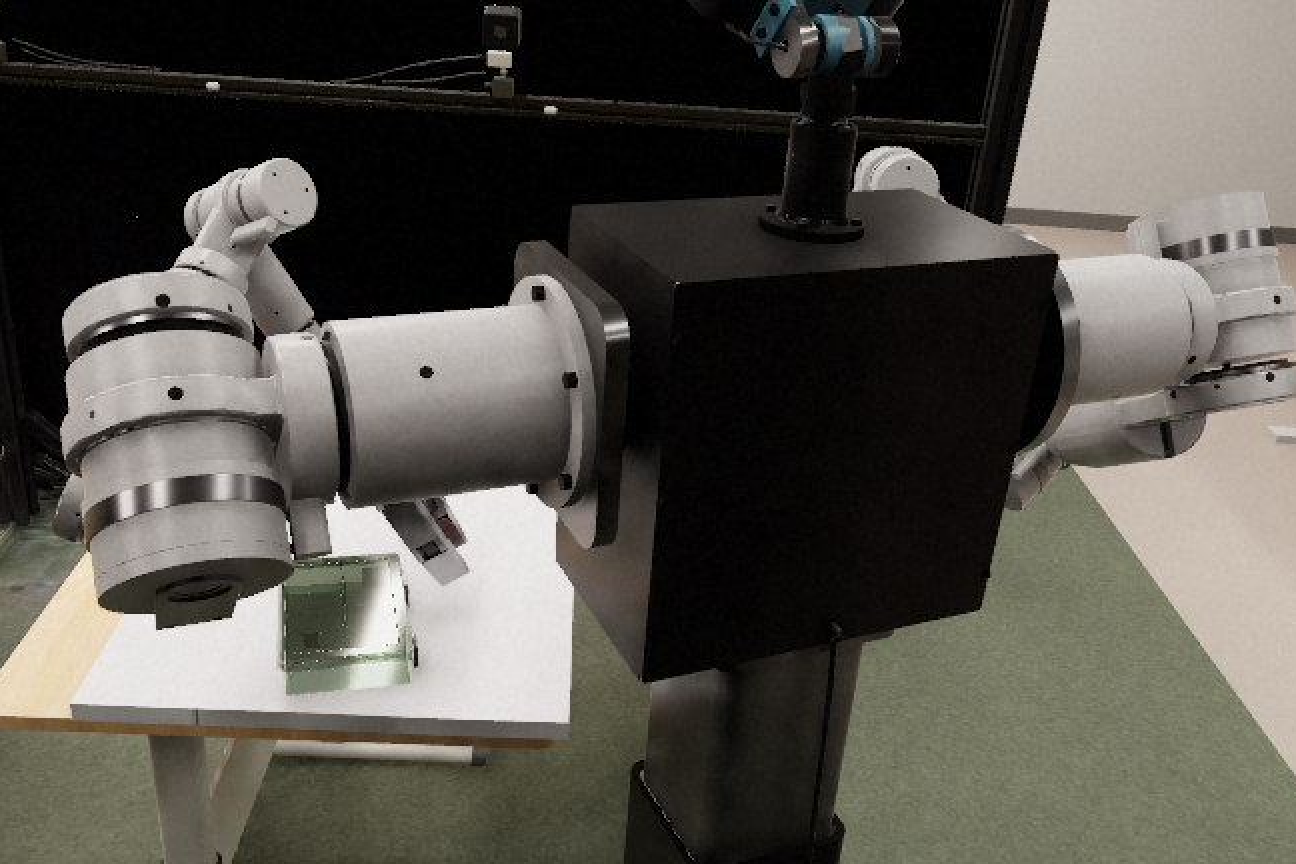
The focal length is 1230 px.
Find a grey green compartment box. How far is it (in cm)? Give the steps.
Location: (343, 625)
Edge pixels: (278, 629), (407, 616)
Size in pixels = √((407 - 278)² + (629 - 616)²) = 130 px
True size ≈ 13.4 cm
Depth = focal length × true size / size in pixels = 1230 × 13.4 / 130 = 126.8 cm
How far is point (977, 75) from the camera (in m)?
2.55
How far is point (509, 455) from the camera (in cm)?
73.7
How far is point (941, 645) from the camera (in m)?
2.66
